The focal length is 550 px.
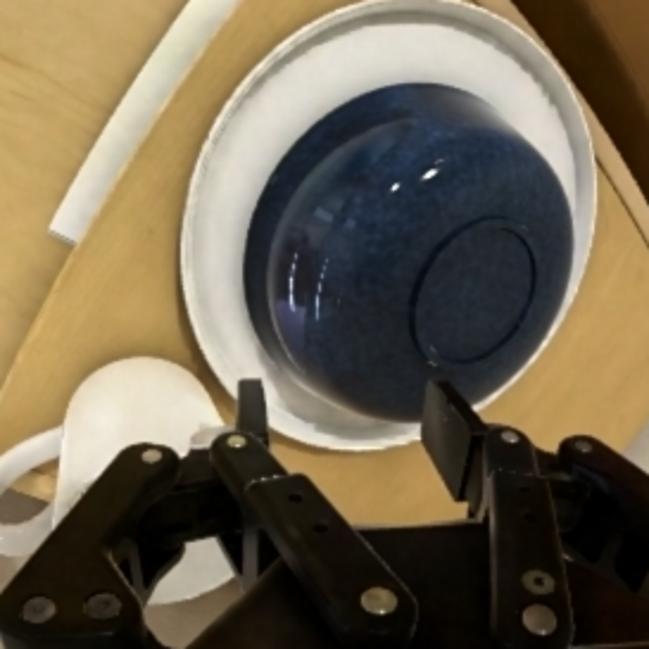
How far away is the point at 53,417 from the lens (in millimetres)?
271

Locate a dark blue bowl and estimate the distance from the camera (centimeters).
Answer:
(424, 286), 23.0 centimeters

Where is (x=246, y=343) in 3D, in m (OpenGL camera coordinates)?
(-0.041, -0.010, -0.289)

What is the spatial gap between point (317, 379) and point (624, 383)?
34.9cm

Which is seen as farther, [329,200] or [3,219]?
[3,219]

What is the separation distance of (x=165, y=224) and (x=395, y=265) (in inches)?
4.35

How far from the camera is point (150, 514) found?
107mm

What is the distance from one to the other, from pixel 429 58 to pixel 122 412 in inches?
8.87

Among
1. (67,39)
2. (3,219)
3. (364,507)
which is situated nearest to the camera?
(67,39)

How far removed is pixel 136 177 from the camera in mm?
239

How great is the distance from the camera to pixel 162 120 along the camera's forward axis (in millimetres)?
232

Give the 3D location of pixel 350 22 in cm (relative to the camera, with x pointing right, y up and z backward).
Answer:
(1.6, 14.3, -23.7)

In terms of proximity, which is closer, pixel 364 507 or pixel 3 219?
pixel 3 219

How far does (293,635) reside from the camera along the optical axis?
6.8 centimetres

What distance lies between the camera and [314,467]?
0.359 meters

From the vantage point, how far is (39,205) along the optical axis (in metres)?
0.257

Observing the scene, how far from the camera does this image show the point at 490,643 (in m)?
0.067

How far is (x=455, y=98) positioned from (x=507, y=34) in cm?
5.8
